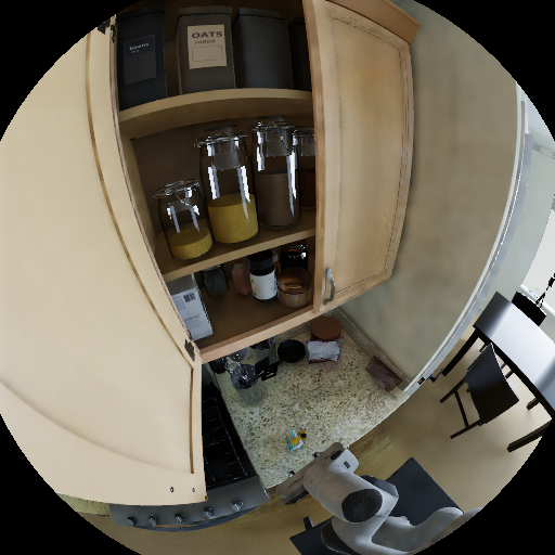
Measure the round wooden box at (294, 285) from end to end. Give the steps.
Physical span ≈ 12.7 cm
Opposite edges: (294, 266), (294, 306)
Span in pixels = 306 - 266 = 40 px
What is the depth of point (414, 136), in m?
0.443
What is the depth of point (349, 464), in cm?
31.8
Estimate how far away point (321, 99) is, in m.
0.290
